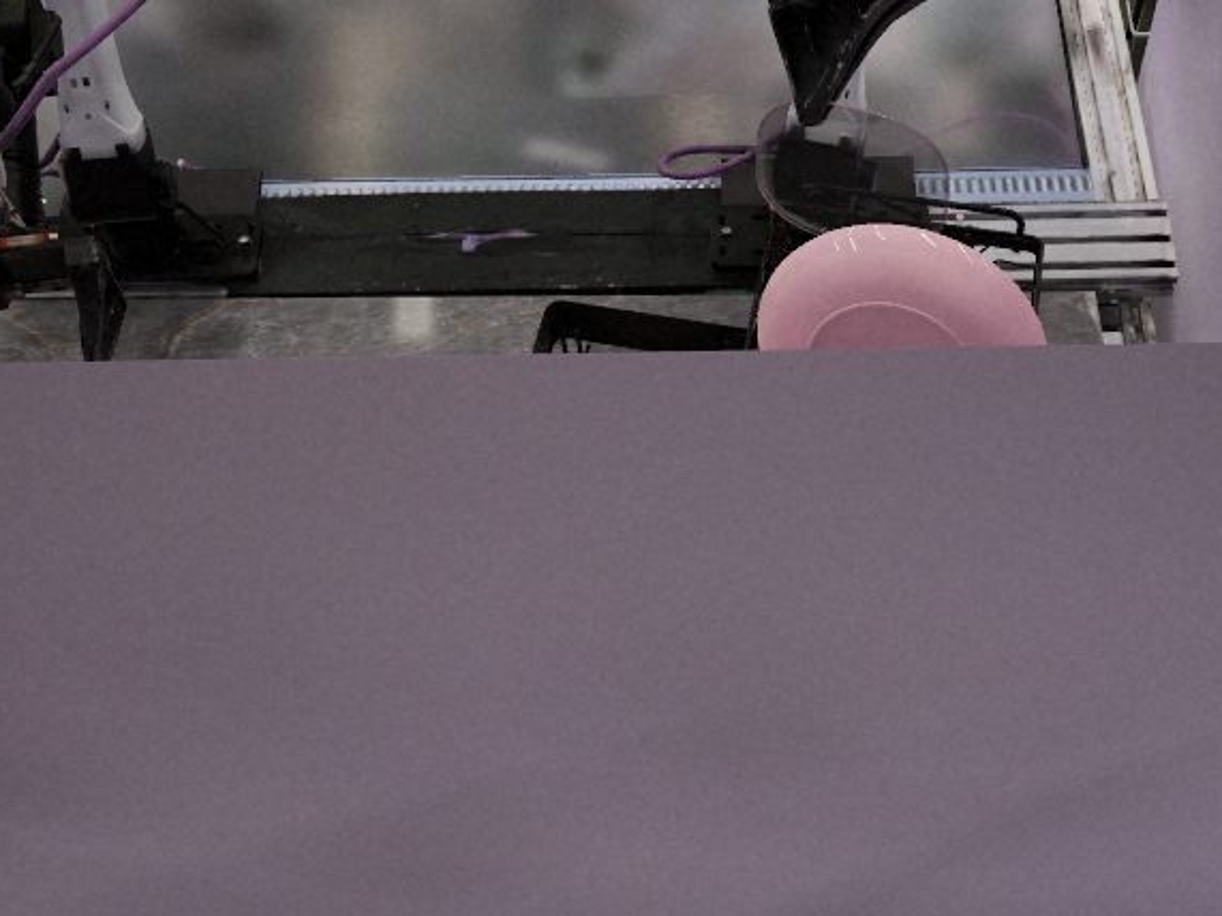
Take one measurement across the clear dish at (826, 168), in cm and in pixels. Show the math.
Actual size ≈ 14.0 cm
Opposite edges: (755, 168), (948, 168)
Size in the image = 948 − 755 = 193 px
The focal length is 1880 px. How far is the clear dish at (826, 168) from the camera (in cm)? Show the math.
Depth = focal length × actual size / size in the image = 1880 × 14.0 / 193 = 136.4 cm
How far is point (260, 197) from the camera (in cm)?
174.6
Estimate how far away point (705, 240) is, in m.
1.72
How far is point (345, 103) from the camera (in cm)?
181.0
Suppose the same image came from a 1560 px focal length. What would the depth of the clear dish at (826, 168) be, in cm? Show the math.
Depth = focal length × actual size / size in the image = 1560 × 14.0 / 193 = 113.2 cm
